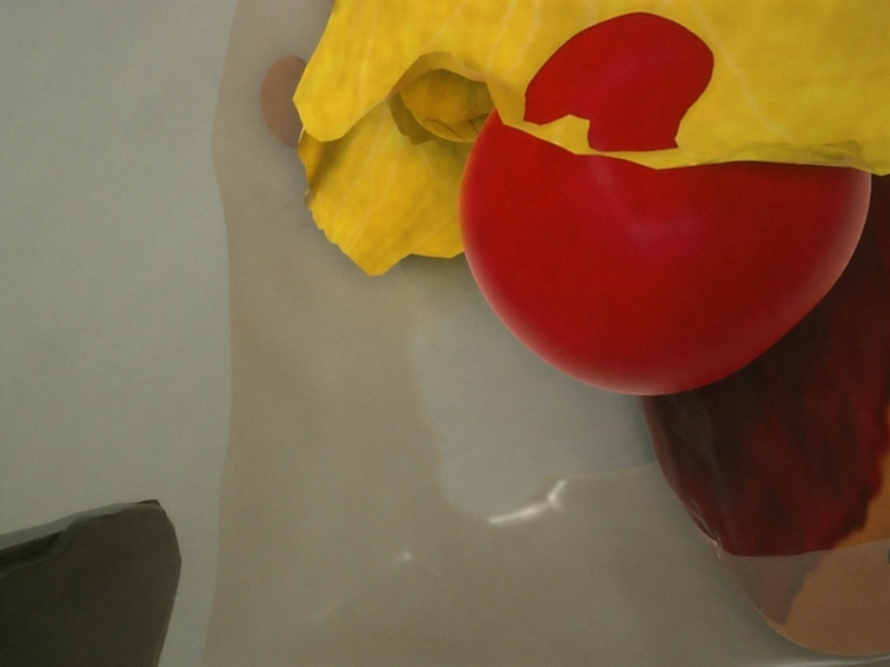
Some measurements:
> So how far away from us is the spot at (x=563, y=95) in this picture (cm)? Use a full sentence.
The distance between the lens and the spot at (x=563, y=95) is 15.0 centimeters.
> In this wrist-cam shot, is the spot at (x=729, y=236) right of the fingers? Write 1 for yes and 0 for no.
1
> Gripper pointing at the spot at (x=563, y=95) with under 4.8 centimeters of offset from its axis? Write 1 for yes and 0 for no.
1
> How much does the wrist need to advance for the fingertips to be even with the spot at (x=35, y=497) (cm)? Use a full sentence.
Counting only the direction the gripper points, the spot at (x=35, y=497) is ahead of the jaw tips by 7.3 centimeters.
